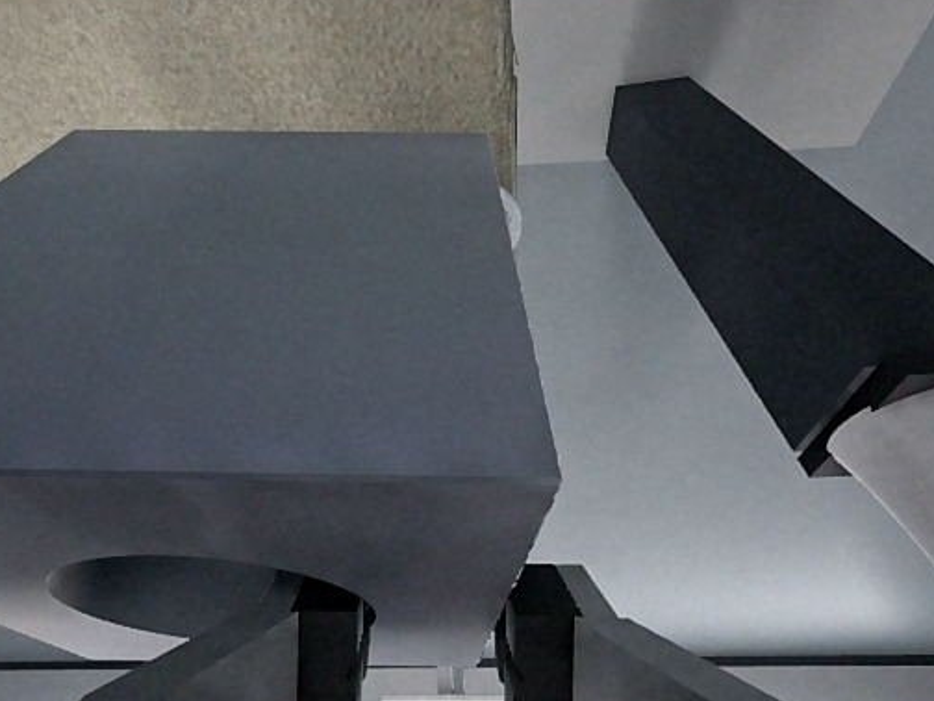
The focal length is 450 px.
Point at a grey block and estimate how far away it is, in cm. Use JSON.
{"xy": [241, 414], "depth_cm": 4.6}
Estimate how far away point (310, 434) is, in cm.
4.4
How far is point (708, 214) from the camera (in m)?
0.61
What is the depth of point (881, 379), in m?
0.38
